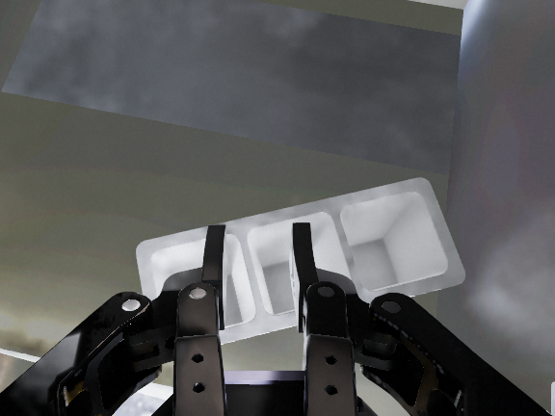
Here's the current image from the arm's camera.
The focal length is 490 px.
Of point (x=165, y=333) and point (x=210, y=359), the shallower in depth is point (x=210, y=359).
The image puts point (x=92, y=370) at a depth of 123 mm.
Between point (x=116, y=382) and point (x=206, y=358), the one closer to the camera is point (x=206, y=358).
